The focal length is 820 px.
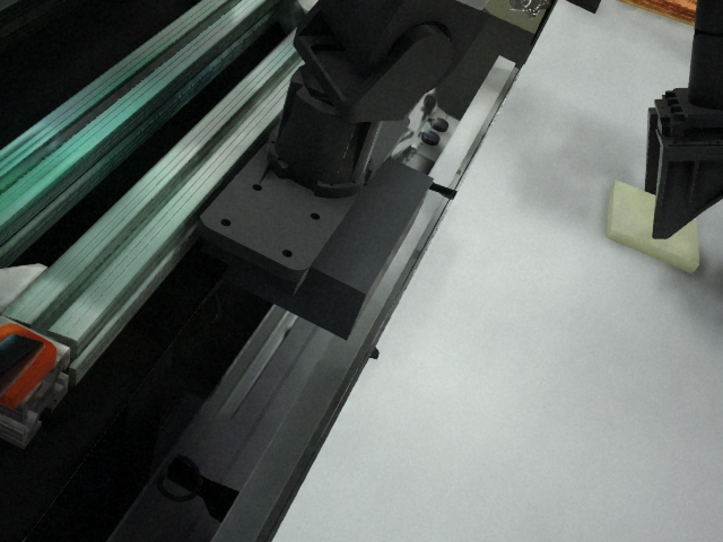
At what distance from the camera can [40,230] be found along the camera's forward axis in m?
0.477

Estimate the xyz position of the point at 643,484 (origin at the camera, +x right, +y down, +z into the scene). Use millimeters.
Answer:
(172, 130, 499)

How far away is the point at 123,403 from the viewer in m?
0.422

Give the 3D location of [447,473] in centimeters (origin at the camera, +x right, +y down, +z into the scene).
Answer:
(4.9, 11.5, 46.4)

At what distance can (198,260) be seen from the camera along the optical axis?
507 millimetres

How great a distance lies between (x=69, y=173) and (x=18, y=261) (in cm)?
5.9

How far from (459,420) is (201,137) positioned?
0.242 meters

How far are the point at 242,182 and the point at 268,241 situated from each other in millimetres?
51

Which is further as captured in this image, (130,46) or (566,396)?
(130,46)

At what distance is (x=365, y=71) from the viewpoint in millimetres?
457

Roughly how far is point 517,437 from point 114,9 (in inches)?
18.44

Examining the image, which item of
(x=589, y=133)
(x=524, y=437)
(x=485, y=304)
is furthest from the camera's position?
(x=589, y=133)

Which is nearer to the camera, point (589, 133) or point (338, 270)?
point (338, 270)

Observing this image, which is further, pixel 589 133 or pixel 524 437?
pixel 589 133

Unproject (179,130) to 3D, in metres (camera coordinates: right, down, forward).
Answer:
(-0.131, -0.101, 0.589)

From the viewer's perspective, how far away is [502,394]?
0.518m

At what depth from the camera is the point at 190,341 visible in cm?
145.5

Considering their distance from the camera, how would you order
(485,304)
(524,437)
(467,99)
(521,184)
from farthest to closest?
1. (467,99)
2. (521,184)
3. (485,304)
4. (524,437)

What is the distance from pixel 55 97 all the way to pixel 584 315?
407mm

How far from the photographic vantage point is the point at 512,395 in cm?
51.9

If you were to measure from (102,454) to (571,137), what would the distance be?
53.3 cm

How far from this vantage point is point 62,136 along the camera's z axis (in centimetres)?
50.4

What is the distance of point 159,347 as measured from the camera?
17.84 inches
